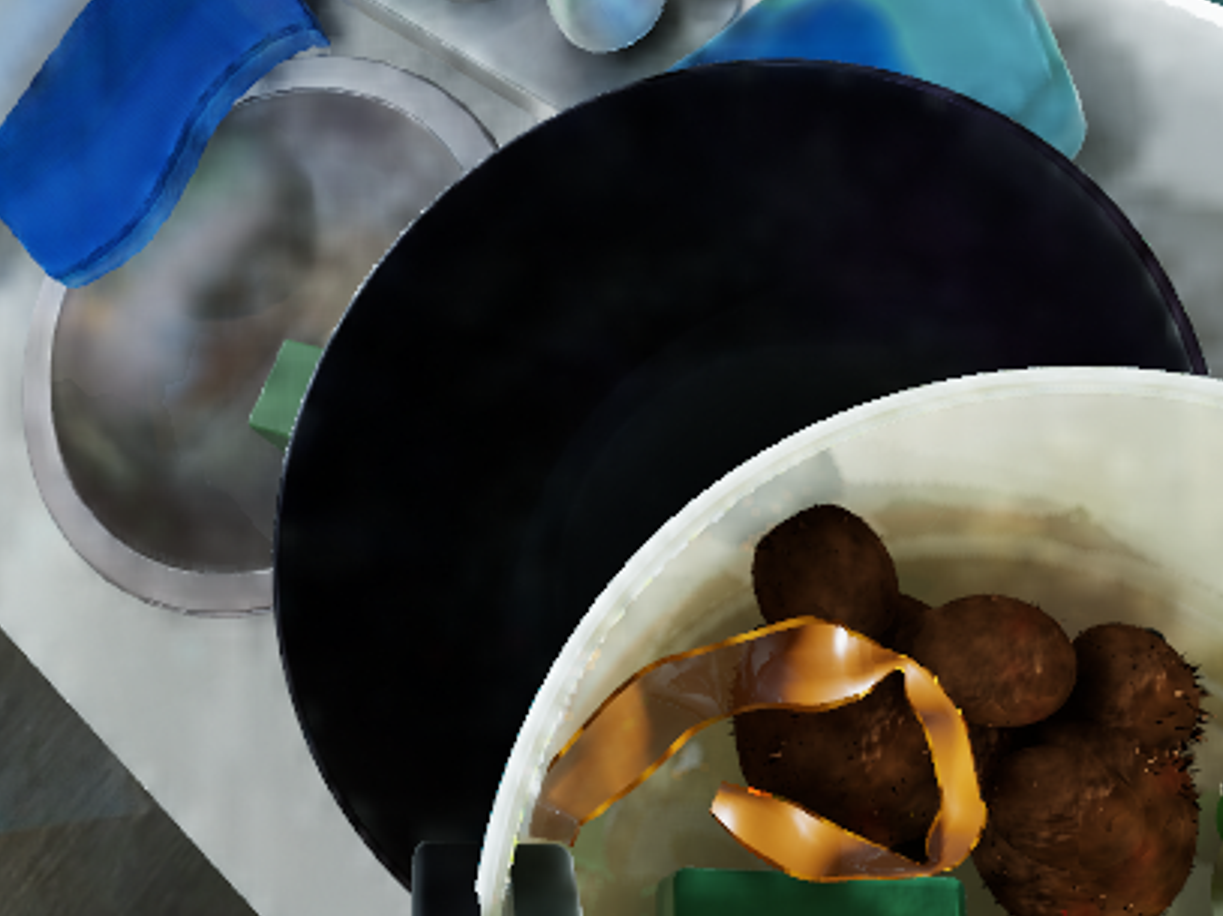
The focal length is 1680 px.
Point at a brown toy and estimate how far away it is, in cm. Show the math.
Location: (854, 674)
Endpoints: (652, 663), (1198, 794)
Span in pixels = √((1198 − 652)² + (794 − 663)²) = 561 px
Real span ≈ 6.1 cm
Depth = focal length × real span / span in pixels = 1680 × 6.1 / 561 = 18.3 cm
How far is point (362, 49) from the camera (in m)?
0.48
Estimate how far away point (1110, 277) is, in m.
0.29
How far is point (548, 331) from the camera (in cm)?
36.8
